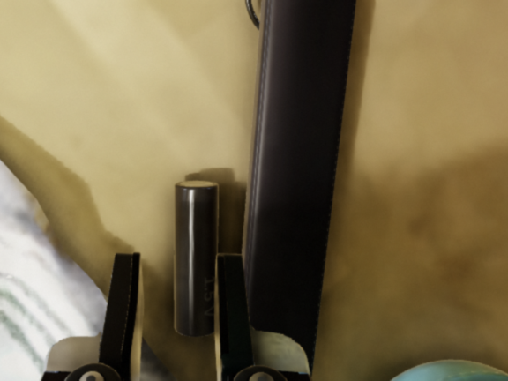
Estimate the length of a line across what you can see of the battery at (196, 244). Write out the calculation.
Real size ≈ 5.0 cm
Edge pixels: (196, 181), (196, 336)
Apparent size = 336 - 181 = 155 px
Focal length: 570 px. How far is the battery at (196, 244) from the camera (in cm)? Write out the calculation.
Depth = focal length · real size / apparent size = 570 · 5.0 / 155 = 18.4 cm
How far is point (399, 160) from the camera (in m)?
0.195
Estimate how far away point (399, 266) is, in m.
0.202
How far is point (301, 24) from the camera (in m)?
0.163
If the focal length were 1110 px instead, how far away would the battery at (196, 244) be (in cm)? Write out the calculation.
Depth = focal length · real size / apparent size = 1110 · 5.0 / 155 = 35.8 cm
